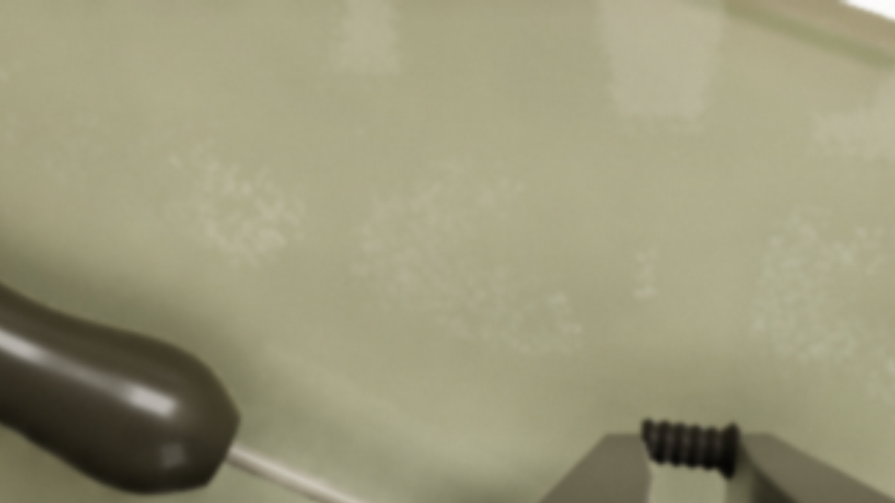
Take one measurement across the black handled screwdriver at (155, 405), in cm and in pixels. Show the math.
True size ≈ 1.6 cm
Opposite edges: (115, 488), (183, 348)
Size in pixels = √((183 − 115)² + (488 − 348)²) = 156 px
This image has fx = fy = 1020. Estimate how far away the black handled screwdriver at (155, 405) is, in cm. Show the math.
Distance = focal length × true size / size in pixels = 1020 × 1.6 / 156 = 10.5 cm
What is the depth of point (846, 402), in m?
0.117
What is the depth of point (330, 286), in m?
0.106
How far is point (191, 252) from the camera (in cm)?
10.3
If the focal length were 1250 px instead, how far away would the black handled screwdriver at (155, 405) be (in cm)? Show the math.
Distance = focal length × true size / size in pixels = 1250 × 1.6 / 156 = 12.8 cm
